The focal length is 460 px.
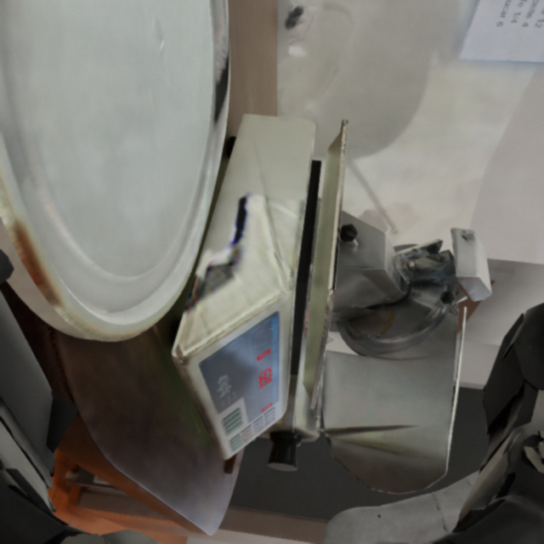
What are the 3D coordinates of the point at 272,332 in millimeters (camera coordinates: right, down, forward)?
(0, 53, 401)

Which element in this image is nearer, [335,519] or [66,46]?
[66,46]

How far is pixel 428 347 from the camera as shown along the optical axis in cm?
86.6

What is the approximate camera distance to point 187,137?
33.9cm

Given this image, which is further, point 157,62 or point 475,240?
point 475,240

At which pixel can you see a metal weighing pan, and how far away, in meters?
(331,184), 0.464 meters

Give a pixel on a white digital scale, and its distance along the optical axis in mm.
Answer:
[227, 383], 417 mm

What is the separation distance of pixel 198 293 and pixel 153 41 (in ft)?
0.605

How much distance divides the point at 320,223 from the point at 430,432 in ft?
1.673

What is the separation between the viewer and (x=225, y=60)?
0.391 metres

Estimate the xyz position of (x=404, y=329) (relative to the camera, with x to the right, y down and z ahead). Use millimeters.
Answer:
(264, 114, 911)

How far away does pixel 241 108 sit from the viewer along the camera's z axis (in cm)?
57.2

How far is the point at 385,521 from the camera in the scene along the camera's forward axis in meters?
0.618

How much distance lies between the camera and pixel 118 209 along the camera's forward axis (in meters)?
0.237

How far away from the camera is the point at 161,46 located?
0.271 metres

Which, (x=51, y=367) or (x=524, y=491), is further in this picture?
(x=51, y=367)

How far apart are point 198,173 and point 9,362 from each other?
30.0 cm

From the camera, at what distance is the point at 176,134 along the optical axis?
1.033 ft

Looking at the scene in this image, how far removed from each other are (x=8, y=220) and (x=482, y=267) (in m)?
0.863
